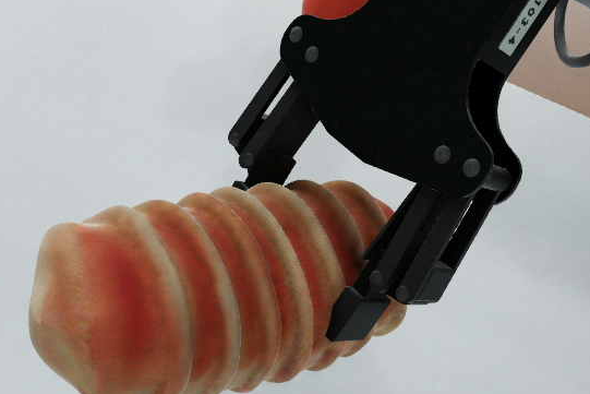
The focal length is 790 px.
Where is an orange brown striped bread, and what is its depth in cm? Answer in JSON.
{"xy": [283, 251], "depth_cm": 23.9}
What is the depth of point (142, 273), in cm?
20.6
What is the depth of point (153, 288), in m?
0.205
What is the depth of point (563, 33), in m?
0.262
